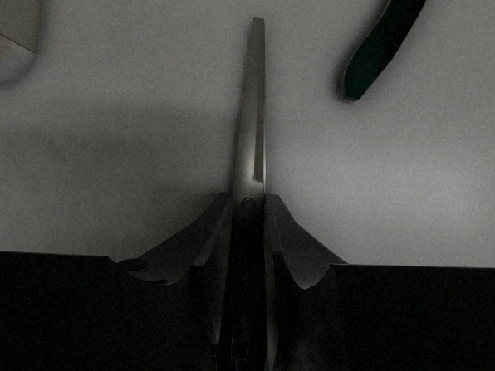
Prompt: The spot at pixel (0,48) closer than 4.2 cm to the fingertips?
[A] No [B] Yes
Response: [A] No

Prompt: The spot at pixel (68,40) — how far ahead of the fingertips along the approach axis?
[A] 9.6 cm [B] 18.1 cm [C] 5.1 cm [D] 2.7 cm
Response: [C] 5.1 cm

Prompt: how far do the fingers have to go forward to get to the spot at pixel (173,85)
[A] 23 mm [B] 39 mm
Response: [B] 39 mm

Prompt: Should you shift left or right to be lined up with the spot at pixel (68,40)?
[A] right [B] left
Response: [B] left

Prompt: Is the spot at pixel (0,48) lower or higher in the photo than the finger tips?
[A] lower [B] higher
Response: [B] higher

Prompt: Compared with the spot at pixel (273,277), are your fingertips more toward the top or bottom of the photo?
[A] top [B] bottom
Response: [A] top

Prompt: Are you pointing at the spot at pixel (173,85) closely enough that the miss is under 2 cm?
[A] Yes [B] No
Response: [B] No

